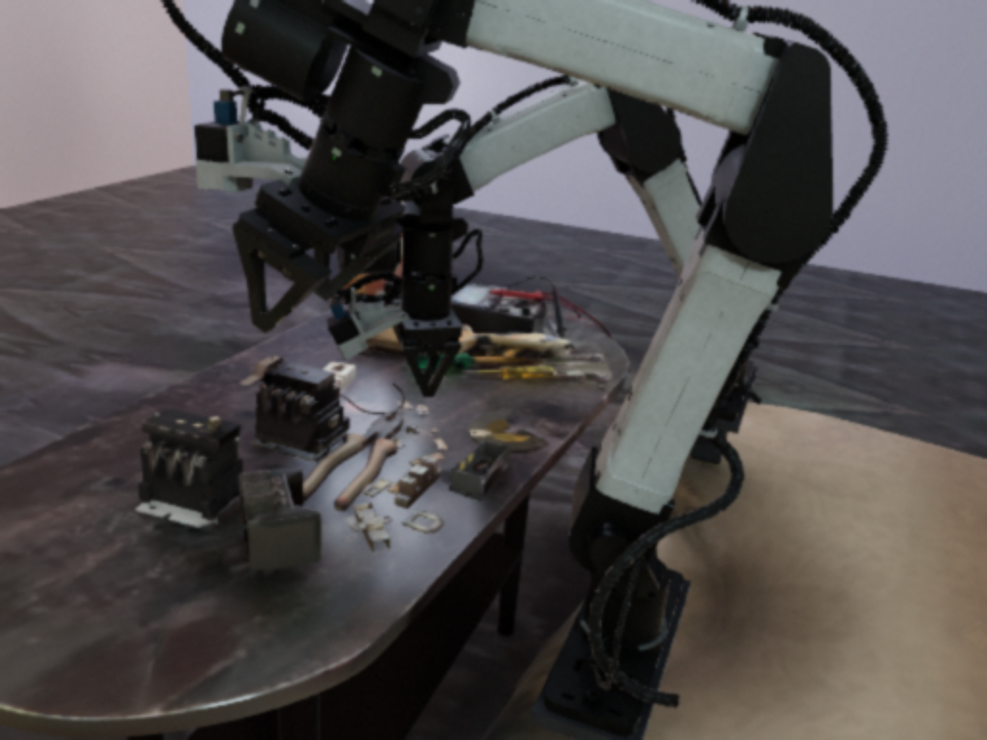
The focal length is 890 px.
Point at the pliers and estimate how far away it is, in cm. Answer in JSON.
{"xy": [386, 448], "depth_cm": 96.7}
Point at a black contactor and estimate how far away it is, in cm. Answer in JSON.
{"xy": [311, 432], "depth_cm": 95.8}
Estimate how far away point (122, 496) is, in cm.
86.9
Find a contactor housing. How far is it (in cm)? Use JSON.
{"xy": [278, 528], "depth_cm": 74.7}
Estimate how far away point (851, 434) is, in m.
1.33
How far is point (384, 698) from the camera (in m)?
1.11
